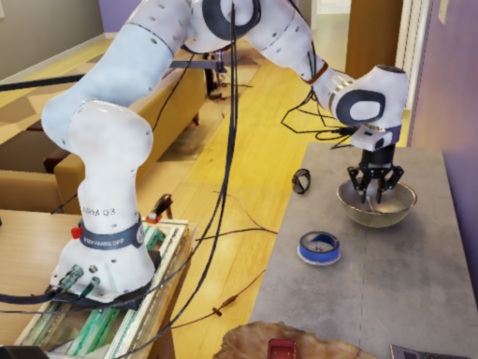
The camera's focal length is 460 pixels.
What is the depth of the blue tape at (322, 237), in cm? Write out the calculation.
Physical span ≈ 9.5 cm
Edges: (299, 246), (339, 246)
Span in the image = 339 - 299 = 40 px
Distance = focal length * physical span / span in the image = 460 * 9.5 / 40 = 109.2 cm
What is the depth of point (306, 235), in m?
1.162
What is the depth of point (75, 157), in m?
2.401
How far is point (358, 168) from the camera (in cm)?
118.8
